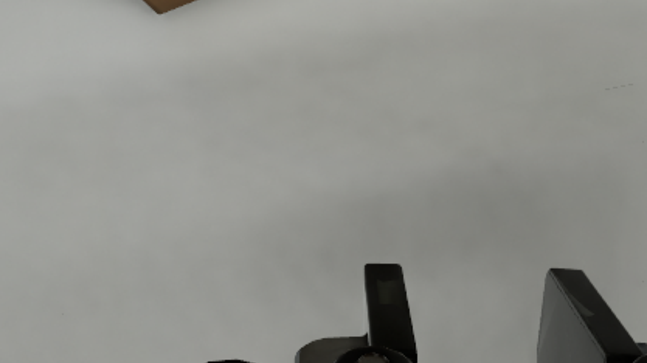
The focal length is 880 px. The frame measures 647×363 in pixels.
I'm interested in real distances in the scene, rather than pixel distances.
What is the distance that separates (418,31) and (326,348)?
0.887 feet

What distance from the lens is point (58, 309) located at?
0.404 meters

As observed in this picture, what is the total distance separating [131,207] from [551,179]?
18.9cm

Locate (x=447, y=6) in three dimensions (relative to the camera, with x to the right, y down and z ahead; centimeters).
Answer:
(5.5, -7.8, 39.0)

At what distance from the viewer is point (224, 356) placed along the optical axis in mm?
381

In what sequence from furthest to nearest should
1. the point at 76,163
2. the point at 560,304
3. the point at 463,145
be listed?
1. the point at 76,163
2. the point at 463,145
3. the point at 560,304

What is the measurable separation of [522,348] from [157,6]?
0.226 m

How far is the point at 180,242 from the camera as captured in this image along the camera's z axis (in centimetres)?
39.6

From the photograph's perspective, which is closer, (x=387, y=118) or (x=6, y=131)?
(x=387, y=118)

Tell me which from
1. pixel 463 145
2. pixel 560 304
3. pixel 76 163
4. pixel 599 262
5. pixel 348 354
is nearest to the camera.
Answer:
pixel 348 354

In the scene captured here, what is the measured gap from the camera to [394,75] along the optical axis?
389 mm

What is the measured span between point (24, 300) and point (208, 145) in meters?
0.112

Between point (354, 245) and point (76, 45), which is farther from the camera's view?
point (76, 45)

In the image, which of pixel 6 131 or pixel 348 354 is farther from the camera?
pixel 6 131

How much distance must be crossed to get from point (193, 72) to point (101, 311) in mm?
117

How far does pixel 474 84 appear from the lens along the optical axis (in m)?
0.380

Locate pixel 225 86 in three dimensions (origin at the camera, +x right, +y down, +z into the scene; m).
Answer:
(-0.045, -0.044, 0.407)

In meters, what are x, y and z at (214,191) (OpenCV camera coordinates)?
(-0.049, 0.005, 0.398)

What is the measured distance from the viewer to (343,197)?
38.3 centimetres

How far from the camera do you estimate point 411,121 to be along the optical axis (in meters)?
0.383

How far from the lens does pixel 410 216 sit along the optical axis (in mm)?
374

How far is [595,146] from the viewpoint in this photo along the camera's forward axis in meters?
0.362

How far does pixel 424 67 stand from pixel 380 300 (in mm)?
247
